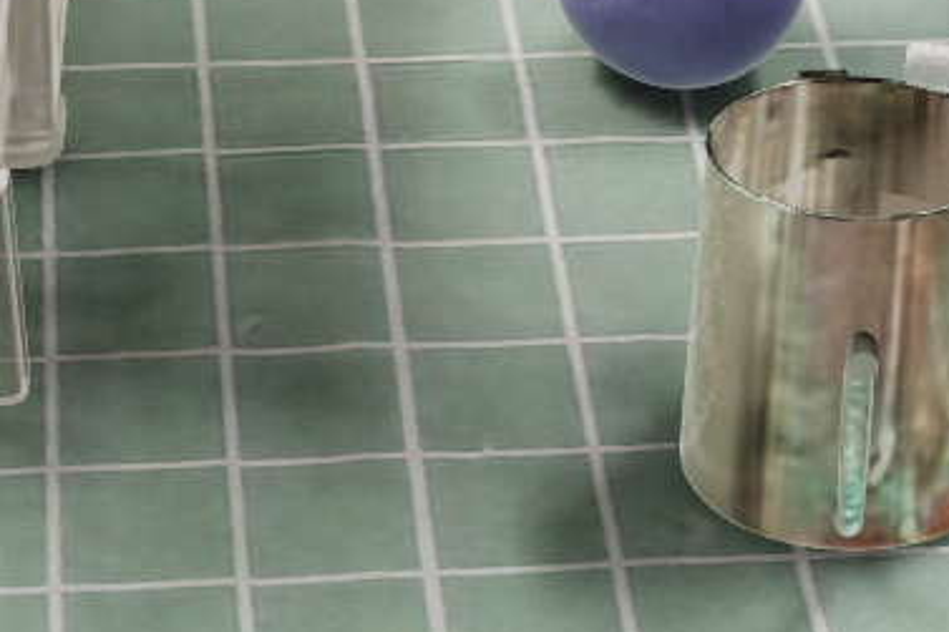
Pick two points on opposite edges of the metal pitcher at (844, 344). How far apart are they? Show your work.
True size ~ 10.5 cm
Edge pixels: (843, 551), (847, 70)
Size in pixels = sqrt((847 - 843)**2 + (551 - 70)**2) = 481 px
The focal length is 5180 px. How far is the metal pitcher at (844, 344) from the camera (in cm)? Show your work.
Depth = focal length * true size / size in pixels = 5180 * 10.5 / 481 = 113.1 cm
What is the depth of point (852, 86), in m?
1.113
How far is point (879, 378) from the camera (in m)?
1.074
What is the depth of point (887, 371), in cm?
107.4
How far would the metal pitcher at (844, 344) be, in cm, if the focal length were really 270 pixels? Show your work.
Depth = focal length * true size / size in pixels = 270 * 10.5 / 481 = 5.9 cm
